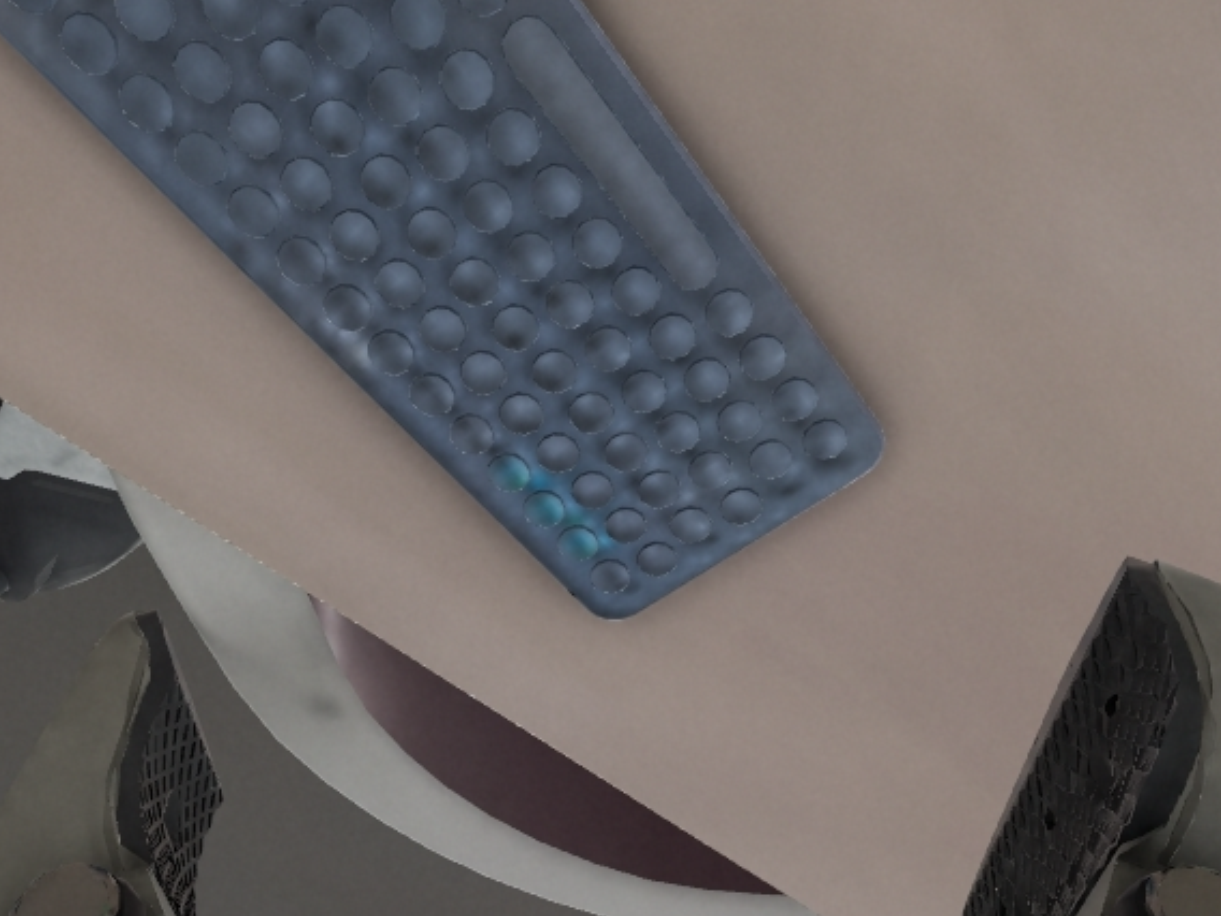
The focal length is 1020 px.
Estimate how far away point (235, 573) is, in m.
0.448
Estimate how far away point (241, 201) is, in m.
0.279
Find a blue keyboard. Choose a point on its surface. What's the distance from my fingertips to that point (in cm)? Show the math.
Where the fingertips would meet: pixel (616, 596), depth ≈ 13.1 cm
Blue keyboard: pixel (581, 321), depth ≈ 29.8 cm
Ahead = object depth - fingertip depth = 29.8 - 13.1 = 16.7 cm
Right of the fingertips ≈ -0.5 cm
Down from the fingertips ≈ -8.2 cm
Total distance = sqrt(ahead^2 + right^2 + down^2) = sqrt(16.7^2 + (-0.5)^2 + (-8.2)^2) = 18.6 cm
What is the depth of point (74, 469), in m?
0.824
